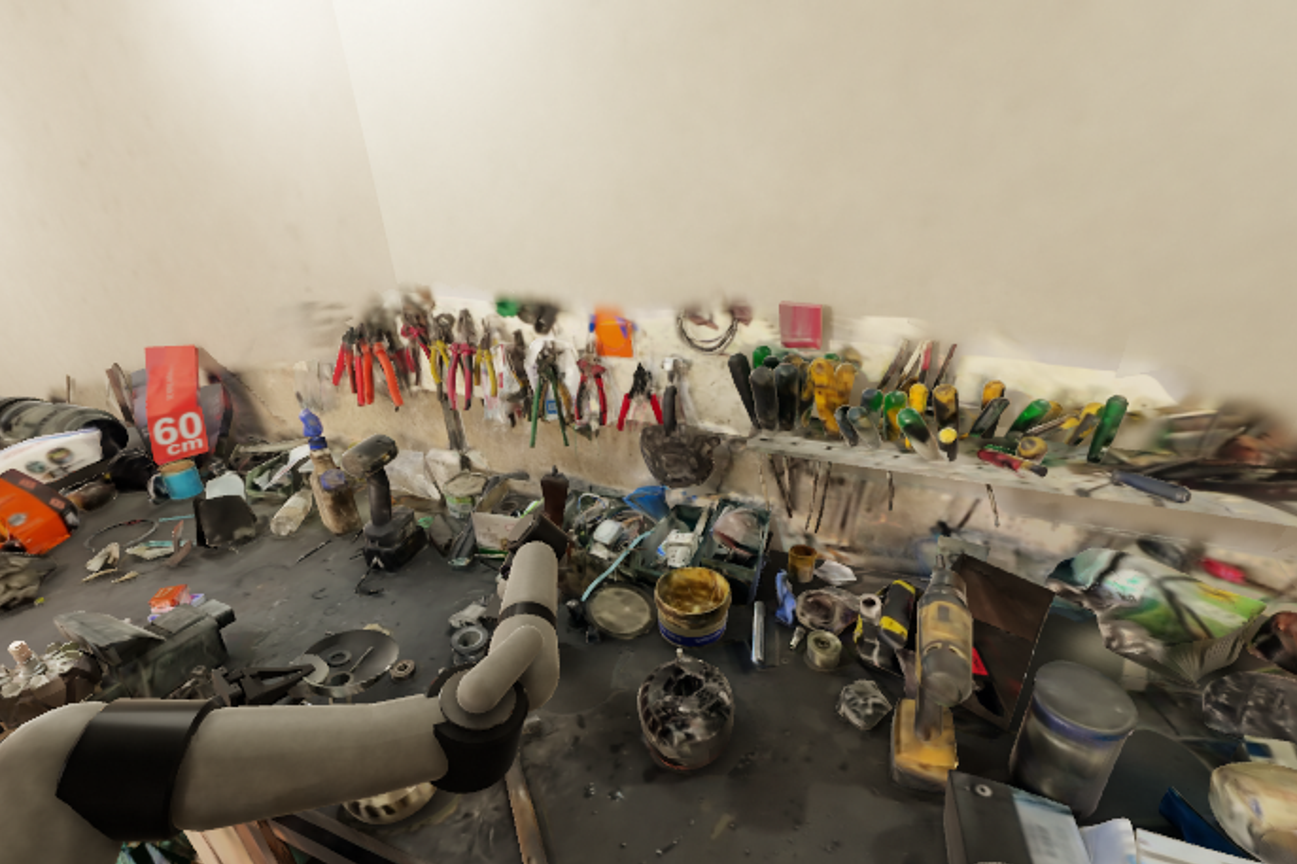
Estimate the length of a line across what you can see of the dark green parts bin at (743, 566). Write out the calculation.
Actual span ≈ 11.7 cm
Edge pixels: (703, 545), (766, 561)
Span in the image = √((766 - 703)² + (561 - 545)²) = 65 px
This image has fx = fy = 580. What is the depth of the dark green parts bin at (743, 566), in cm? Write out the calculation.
Distance from the camera = focal length · actual span / span in the image = 580 · 11.7 / 65 = 104.4 cm
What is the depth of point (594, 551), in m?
1.09
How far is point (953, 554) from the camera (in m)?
0.97
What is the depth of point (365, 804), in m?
0.66
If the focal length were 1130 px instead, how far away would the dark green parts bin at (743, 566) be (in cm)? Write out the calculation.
Distance from the camera = focal length · actual span / span in the image = 1130 · 11.7 / 65 = 203.4 cm
